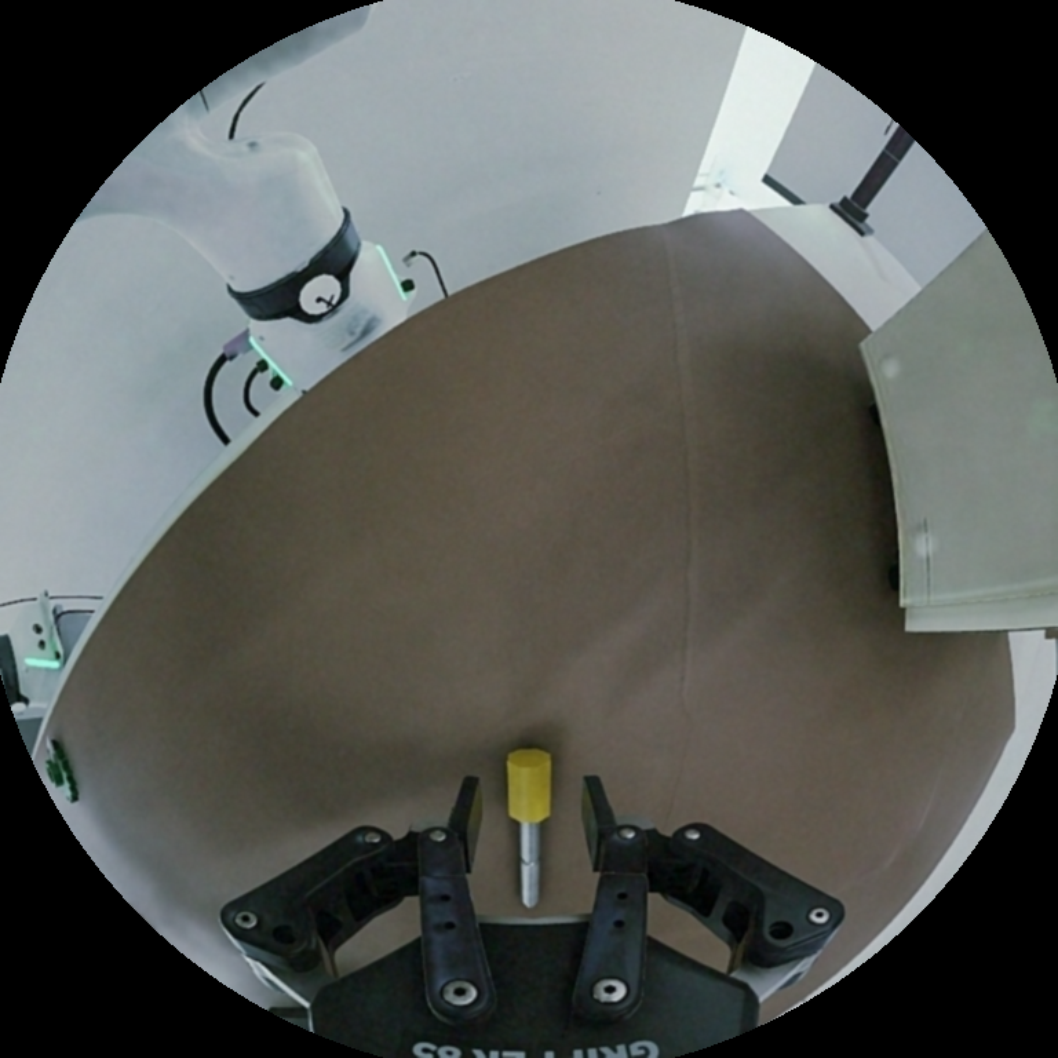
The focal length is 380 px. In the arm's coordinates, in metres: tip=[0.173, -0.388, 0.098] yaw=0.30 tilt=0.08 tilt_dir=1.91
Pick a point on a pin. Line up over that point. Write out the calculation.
Pin: pixel (532, 770)
Where the gripper would land: (531, 772)
Gap right in the picture: about 0.000 m
Gap up in the picture: about 0.001 m
Picture right, in the arm's axes = (cos(yaw), sin(yaw)) = (cos(0.30), sin(0.30)) = (0.955, 0.296)
Picture up, in the arm's axes = (-sin(yaw), cos(yaw)) = (-0.296, 0.955)
Move = gap right * picture right + gap up * picture up = 0.000 * (0.955, 0.296) + 0.001 * (-0.296, 0.955) = (0.000, 0.001) m
New position = tip + move = (0.173, -0.388) + (0.000, 0.001) = (0.173, -0.387) m
Distance to move = sqrt(0.000^2 + 0.001^2) = 0.001 m
Lined up already (within 0.02 m)? 0.001 < 0.02, so yes
